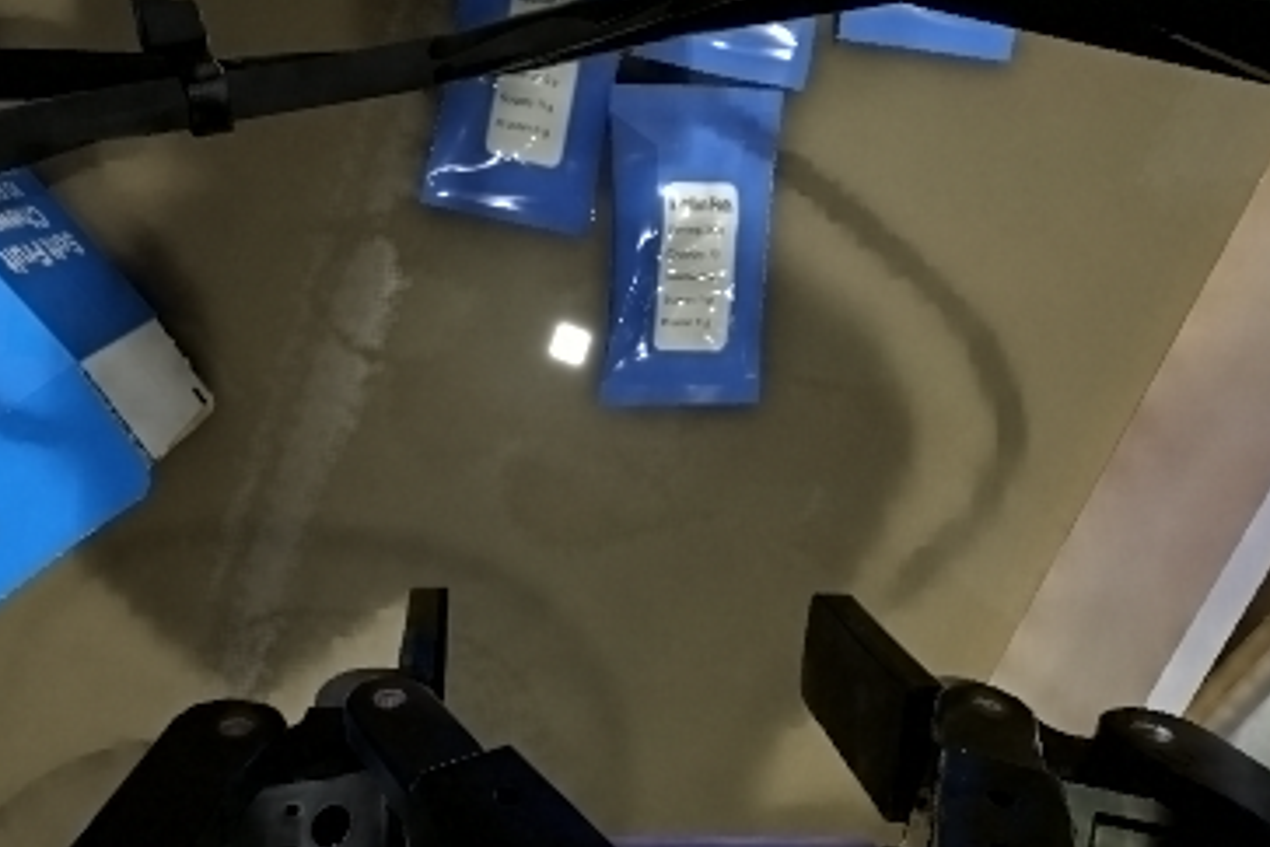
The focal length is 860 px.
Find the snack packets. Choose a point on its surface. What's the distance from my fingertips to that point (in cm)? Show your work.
Where the fingertips would meet: pixel (624, 624), depth ≈ 16.7 cm
Snack packets: pixel (659, 215), depth ≈ 24.2 cm
Ahead = object depth - fingertip depth = 24.2 - 16.7 = 7.5 cm
Right of the fingertips ≈ 1.9 cm
Down from the fingertips ≈ -10.1 cm
Total distance = √(ahead² + right² + down²) = √(7.5² + 1.9² + (-10.1)²) = 12.7 cm
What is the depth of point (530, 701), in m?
0.29
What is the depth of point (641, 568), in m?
0.28
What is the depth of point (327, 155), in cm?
24.5
